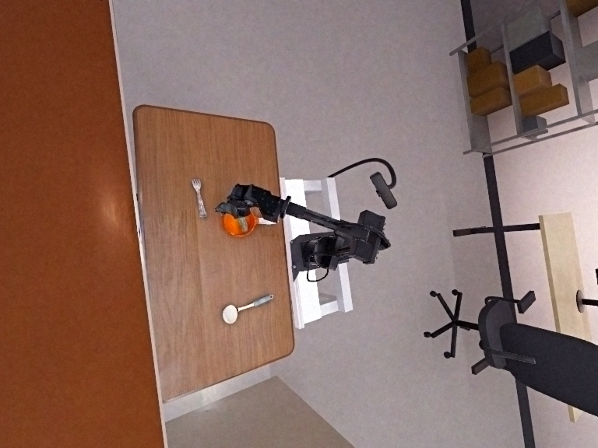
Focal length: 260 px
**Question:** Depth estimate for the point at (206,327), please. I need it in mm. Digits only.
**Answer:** 692

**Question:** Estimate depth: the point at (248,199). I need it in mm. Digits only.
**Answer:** 534

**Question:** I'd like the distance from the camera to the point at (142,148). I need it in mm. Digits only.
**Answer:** 657

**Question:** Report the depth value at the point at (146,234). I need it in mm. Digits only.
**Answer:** 643

